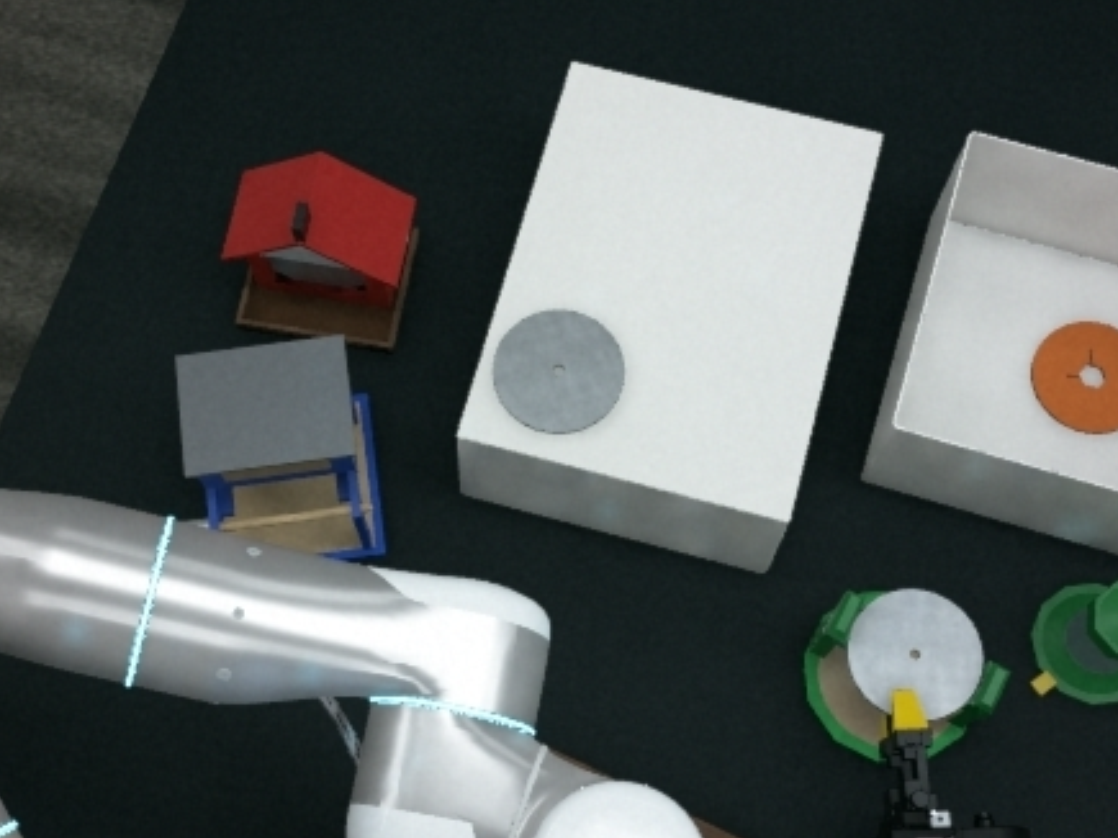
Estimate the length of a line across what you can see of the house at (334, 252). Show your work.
Real span ≈ 17.7 cm
Edge pixels: (229, 229), (410, 269)
Apparent span = √((410 - 229)² + (269 - 229)²) = 185 px
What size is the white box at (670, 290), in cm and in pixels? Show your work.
Real span ≈ 39.6 cm
Edge pixels: (609, 534), (719, 95)
Apparent span = √((719 - 609)² + (534 - 95)²) = 453 px
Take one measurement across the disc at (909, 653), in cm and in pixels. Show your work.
Real span ≈ 10.9 cm
Edge pixels: (853, 625), (976, 686)
Apparent span = √((976 - 853)² + (686 - 625)²) = 137 px
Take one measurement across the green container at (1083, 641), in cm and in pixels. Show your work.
Real span ≈ 10.8 cm
Edge pixels: (1101, 583), (1101, 704)
Apparent span = 704 - 583 = 121 px
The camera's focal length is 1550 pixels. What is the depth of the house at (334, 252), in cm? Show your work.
Depth = focal length × real span / apparent span = 1550 × 17.7 / 185 = 148.3 cm
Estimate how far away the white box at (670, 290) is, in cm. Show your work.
Depth = focal length × real span / apparent span = 1550 × 39.6 / 453 = 135.5 cm
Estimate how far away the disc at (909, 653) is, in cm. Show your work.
Depth = focal length × real span / apparent span = 1550 × 10.9 / 137 = 123.3 cm
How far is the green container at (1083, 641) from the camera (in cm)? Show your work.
Depth = focal length × real span / apparent span = 1550 × 10.8 / 121 = 138.3 cm
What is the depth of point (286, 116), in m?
1.533
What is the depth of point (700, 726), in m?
1.354
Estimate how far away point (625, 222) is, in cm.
133.1
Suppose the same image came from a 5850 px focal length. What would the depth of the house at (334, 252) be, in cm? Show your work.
Depth = focal length × real span / apparent span = 5850 × 17.7 / 185 = 559.7 cm
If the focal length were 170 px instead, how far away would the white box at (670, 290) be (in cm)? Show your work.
Depth = focal length × real span / apparent span = 170 × 39.6 / 453 = 14.9 cm
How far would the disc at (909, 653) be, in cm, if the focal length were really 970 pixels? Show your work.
Depth = focal length × real span / apparent span = 970 × 10.9 / 137 = 77.2 cm
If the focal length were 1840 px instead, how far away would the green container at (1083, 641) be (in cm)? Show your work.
Depth = focal length × real span / apparent span = 1840 × 10.8 / 121 = 164.2 cm
